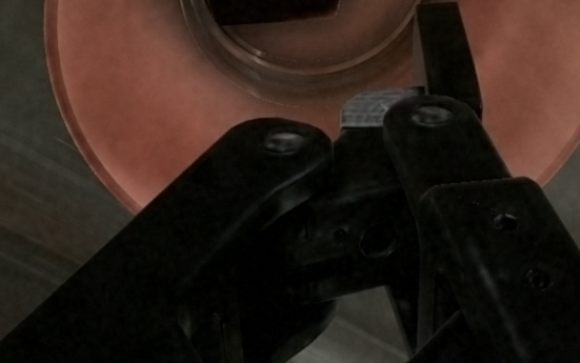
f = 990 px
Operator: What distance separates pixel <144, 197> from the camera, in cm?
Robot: 27.9cm
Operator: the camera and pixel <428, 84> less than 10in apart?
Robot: Yes
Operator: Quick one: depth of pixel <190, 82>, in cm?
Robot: 31.7cm
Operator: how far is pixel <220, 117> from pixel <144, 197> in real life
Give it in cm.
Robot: 5.2cm
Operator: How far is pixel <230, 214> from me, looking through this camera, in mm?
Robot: 107mm
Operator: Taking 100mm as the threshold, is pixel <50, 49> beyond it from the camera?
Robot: Yes
